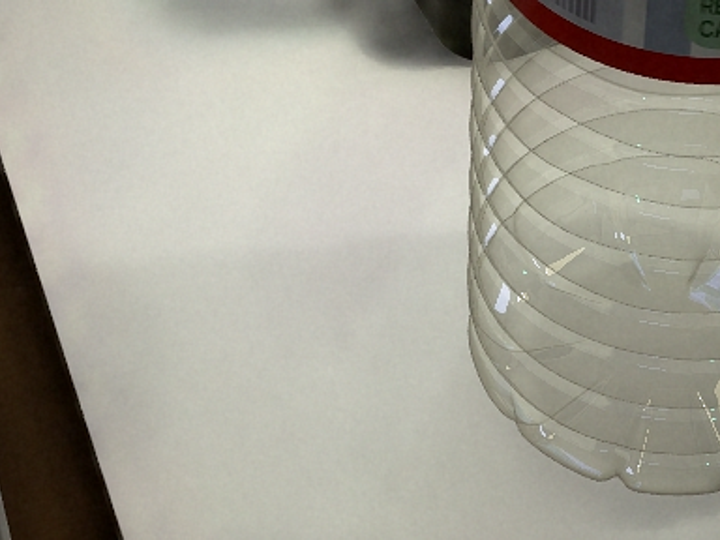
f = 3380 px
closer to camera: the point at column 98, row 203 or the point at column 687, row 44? The point at column 687, row 44
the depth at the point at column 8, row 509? About 53.2 cm
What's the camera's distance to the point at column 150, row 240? About 55.9 cm
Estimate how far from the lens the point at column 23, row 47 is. About 58.8 cm
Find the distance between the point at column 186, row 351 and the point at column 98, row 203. About 3.6 cm
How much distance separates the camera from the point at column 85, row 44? About 58.9 cm
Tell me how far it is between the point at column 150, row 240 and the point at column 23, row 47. About 5.1 cm
